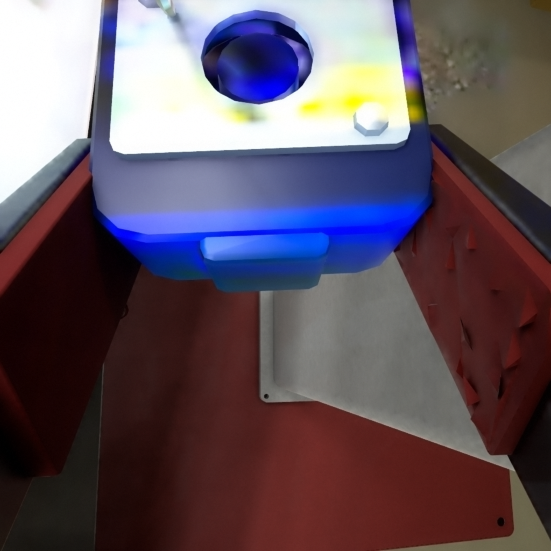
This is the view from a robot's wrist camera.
<question>Camera-to-spot at pixel [189, 451] range?</question>
<answer>Roughly 59.0 centimeters.</answer>
<question>dist the spot at pixel [132, 12] to the spot at pixel [189, 451]?</question>
<answer>59.4 centimeters</answer>
<question>For this image, is the camera closer to the spot at pixel [477, 459] or not, when compared with the spot at pixel [328, 75]?</question>
<answer>no</answer>
<question>Estimate how far the spot at pixel [477, 459] lies from the spot at pixel [248, 9] in the physical scene.</question>
<answer>roughly 74.5 centimeters</answer>
<question>Which is the closer of the two, the spot at pixel [132, 12] or the spot at pixel [173, 395]?</question>
<answer>The spot at pixel [132, 12].</answer>
